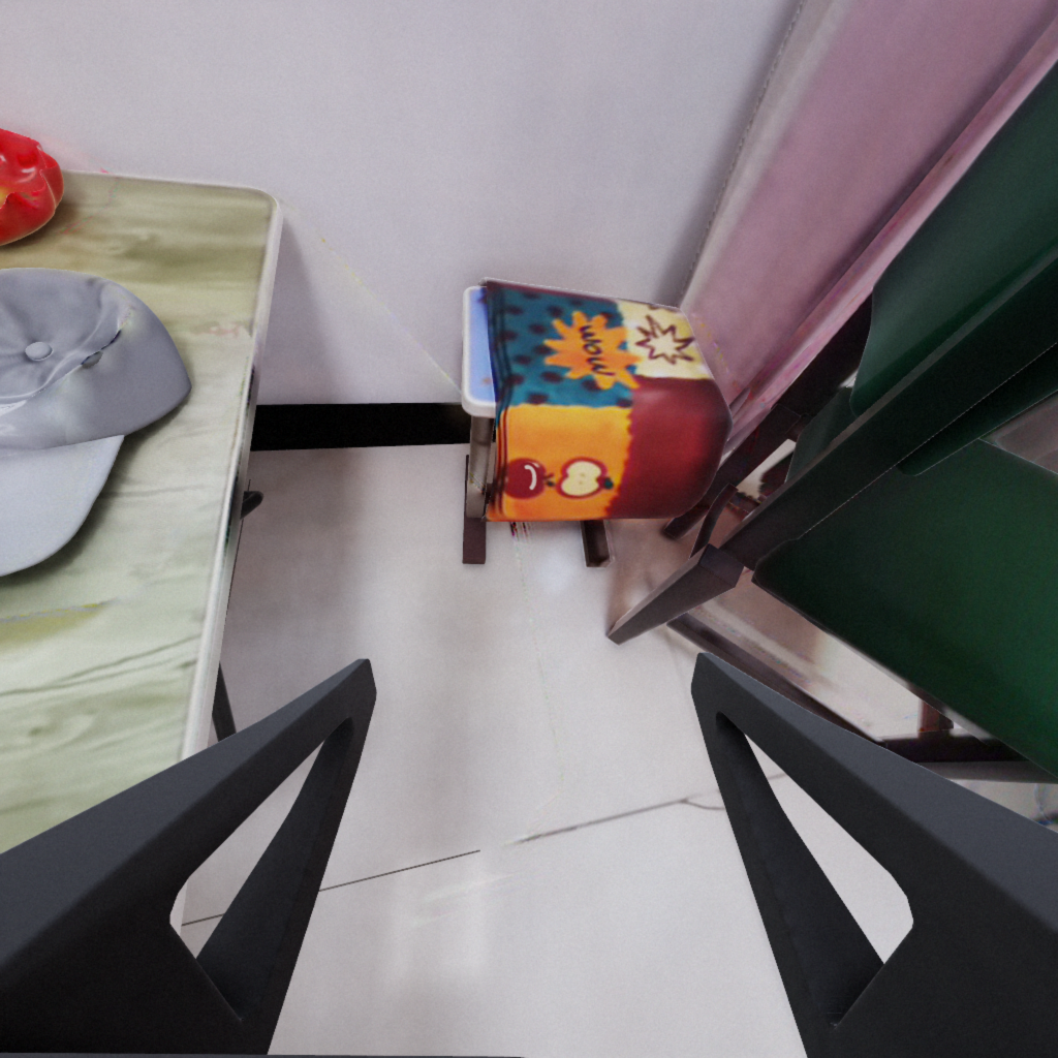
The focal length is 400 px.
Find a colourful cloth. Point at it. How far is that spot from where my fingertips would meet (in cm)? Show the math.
Where the fingertips would meet: pixel (531, 676), depth ≈ 11.2 cm
Colourful cloth: pixel (638, 413), depth ≈ 50.0 cm
Forward = object depth − fingertip depth = 50.0 − 11.2 = 38.8 cm
Right of the fingertips ≈ 13.4 cm
Down from the fingertips ≈ -18.3 cm
Straight-line distance = √(forward² + right² + down²) = √(38.8² + 13.4² + (-18.3)²) = 44.9 cm
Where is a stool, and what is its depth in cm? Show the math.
Location: (474, 471)
Edge pixels: (478, 286), (478, 563)
Size in the image = 563 − 286 = 277 px
Real size ≈ 47.9 cm
Distance = focal length × real size ÷ size in the image = 400 × 47.9 ÷ 277 = 69.2 cm
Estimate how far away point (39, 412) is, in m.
0.254
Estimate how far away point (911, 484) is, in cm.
48.4
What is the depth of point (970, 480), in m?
0.504
